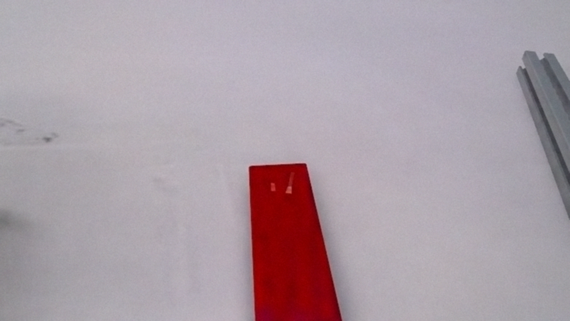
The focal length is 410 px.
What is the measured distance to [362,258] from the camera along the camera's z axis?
0.578 ft

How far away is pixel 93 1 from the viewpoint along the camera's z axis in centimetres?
45.5

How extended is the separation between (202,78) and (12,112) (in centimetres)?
12.8

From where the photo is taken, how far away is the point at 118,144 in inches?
9.44

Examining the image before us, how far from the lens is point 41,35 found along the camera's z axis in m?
0.372

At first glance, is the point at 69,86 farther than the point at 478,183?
Yes

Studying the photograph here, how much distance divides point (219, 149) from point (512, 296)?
0.162 m

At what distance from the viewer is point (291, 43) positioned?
36.8 cm

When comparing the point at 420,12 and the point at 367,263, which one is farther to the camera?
the point at 420,12

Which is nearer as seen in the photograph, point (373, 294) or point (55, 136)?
point (373, 294)

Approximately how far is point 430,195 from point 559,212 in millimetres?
62

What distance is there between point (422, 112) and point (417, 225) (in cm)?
10.9

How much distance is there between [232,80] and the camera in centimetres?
30.7

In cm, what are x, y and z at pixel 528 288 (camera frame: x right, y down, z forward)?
(9.9, 5.2, 16.6)

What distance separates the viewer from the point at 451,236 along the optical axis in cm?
18.7

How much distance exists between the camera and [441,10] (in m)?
0.450

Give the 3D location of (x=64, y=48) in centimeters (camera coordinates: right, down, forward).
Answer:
(-19.0, -9.6, 34.9)

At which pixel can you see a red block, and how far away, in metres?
[297,285], 0.147 metres
